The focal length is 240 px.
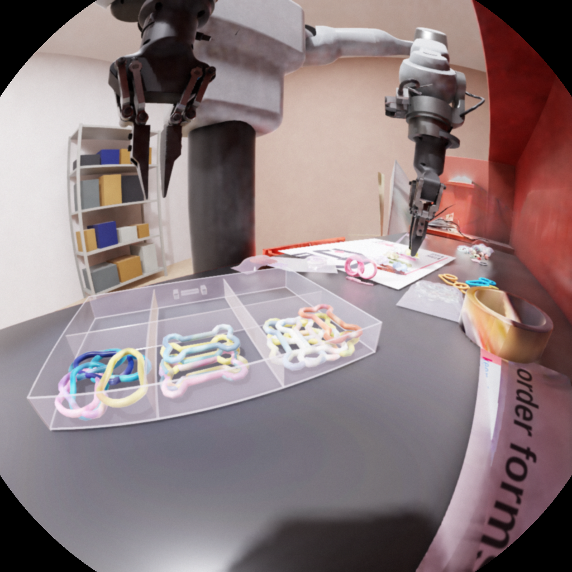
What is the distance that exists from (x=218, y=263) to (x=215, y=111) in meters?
0.26

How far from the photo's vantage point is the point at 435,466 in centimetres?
6.5

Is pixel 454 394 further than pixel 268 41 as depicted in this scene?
No

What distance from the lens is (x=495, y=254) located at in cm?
57.4

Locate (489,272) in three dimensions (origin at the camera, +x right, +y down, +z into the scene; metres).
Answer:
(0.411, -0.028, 0.354)

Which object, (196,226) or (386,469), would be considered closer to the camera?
(386,469)

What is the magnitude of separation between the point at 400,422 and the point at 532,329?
12.9cm

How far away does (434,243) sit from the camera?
0.63m

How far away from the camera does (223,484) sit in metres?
0.07

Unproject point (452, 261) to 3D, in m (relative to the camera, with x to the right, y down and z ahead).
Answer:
(0.358, -0.054, 0.420)

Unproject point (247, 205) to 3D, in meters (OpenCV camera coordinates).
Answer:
(-0.068, -0.140, 0.393)

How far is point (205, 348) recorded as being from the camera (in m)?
0.14

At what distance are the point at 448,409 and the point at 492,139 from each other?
0.98 metres

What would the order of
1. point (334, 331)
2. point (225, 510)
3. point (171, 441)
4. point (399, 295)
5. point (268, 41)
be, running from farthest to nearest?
point (268, 41) > point (399, 295) > point (334, 331) > point (171, 441) > point (225, 510)

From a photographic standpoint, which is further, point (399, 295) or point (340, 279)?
point (340, 279)

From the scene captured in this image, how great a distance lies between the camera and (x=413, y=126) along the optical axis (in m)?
0.25

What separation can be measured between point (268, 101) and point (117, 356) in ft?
1.43

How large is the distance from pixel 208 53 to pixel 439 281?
0.50 m

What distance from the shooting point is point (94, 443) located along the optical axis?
0.07m

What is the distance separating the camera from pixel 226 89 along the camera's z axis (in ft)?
0.90

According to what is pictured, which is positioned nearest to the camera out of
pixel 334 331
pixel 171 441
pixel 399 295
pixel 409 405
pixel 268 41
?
pixel 171 441

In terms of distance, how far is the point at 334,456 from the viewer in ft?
0.26

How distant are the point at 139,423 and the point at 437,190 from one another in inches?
14.93
